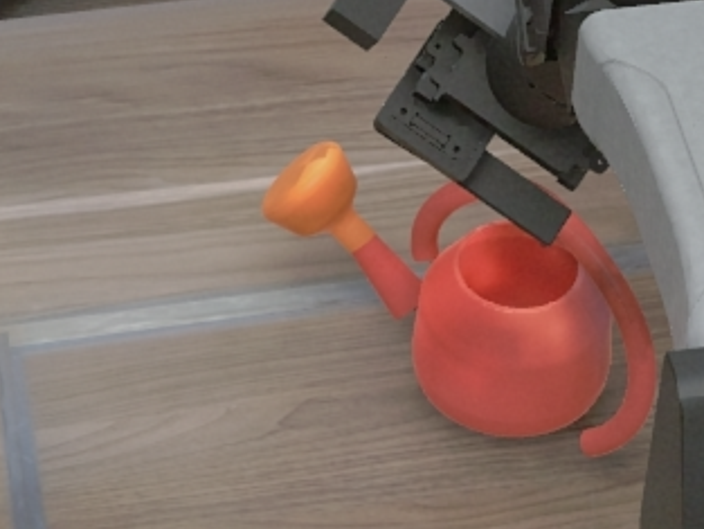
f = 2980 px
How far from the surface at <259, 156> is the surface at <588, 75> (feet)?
2.0 feet.
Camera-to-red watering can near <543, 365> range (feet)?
5.2 feet.
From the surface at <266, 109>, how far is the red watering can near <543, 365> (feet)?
1.0 feet.
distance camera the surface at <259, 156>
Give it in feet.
5.8 feet.
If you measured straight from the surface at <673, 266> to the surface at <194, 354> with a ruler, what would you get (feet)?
2.0 feet.
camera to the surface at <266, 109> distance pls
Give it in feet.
5.9 feet.
